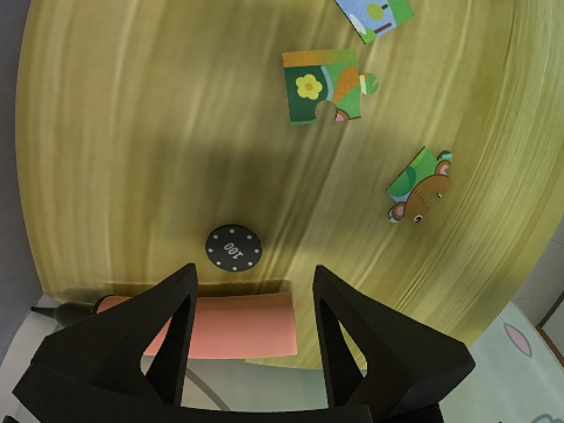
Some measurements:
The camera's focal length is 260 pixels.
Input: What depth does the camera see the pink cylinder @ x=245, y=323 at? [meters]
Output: 0.163 m.
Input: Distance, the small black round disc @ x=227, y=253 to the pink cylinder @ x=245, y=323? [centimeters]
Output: 4.9 cm.
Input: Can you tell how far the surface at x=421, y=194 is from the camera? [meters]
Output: 0.168 m.
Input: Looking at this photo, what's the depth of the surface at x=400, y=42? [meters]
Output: 0.123 m.
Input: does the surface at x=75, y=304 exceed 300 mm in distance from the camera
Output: Nope.
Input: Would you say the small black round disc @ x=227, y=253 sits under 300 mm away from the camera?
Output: Yep.
